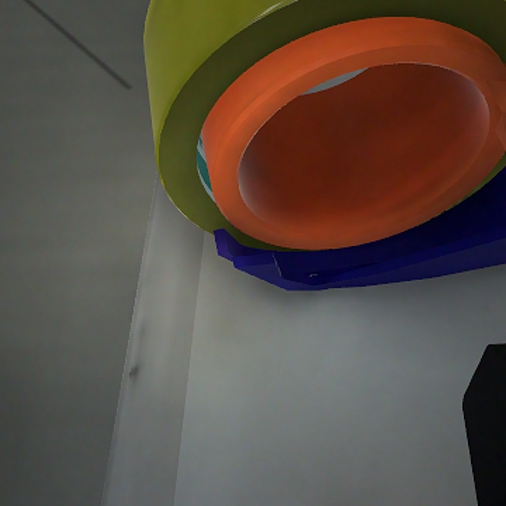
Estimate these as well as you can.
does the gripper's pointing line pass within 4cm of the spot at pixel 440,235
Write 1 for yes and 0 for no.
0

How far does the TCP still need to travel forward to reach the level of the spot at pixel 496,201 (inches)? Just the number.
4.6

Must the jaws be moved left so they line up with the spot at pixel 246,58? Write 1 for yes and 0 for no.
0

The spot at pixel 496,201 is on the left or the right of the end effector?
right

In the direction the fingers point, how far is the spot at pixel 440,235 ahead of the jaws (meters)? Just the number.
0.103

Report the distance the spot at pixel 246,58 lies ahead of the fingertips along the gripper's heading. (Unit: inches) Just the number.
3.2

